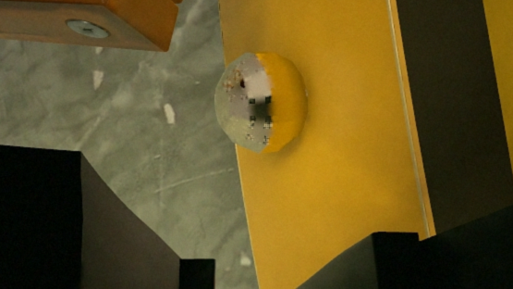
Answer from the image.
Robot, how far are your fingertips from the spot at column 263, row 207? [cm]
9.4 cm.
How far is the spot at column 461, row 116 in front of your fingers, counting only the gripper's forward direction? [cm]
3.9 cm.
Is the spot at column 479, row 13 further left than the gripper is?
No.
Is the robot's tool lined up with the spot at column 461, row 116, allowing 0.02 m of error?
No.
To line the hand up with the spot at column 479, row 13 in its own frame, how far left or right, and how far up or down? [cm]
Right 3.9 cm, up 1.4 cm.
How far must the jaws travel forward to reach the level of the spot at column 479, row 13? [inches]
2.0 in.
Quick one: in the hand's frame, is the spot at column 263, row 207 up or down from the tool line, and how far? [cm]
Down 4.5 cm.
